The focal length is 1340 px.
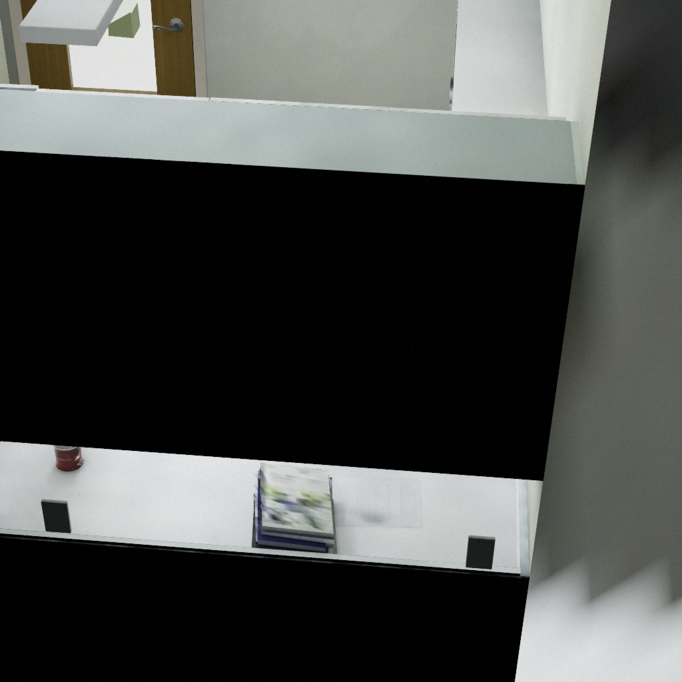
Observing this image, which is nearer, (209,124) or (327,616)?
(209,124)

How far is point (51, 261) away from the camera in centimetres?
331.9

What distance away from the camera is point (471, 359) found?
3381 mm

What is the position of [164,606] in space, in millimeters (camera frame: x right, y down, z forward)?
(-532, 799, 4034)

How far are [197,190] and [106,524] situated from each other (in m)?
1.379

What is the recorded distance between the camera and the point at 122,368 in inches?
137.86

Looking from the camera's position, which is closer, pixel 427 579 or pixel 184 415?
pixel 184 415

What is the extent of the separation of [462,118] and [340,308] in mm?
558

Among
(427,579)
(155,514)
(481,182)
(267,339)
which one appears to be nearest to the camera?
(481,182)

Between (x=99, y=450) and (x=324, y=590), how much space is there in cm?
94.9

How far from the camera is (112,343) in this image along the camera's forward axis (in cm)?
345.6

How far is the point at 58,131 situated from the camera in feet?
10.603

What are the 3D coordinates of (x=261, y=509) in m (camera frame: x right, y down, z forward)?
(-0.236, 0.502, 3.984)

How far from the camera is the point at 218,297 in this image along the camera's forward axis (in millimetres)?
3338

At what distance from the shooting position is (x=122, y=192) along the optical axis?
3.181m

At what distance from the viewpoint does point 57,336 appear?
11.347 feet

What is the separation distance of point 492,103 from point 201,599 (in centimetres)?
182.5

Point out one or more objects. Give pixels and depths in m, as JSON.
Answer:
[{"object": "thin book", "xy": [287, 505], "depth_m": 3.981}, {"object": "magazine", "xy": [299, 545], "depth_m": 3.893}]
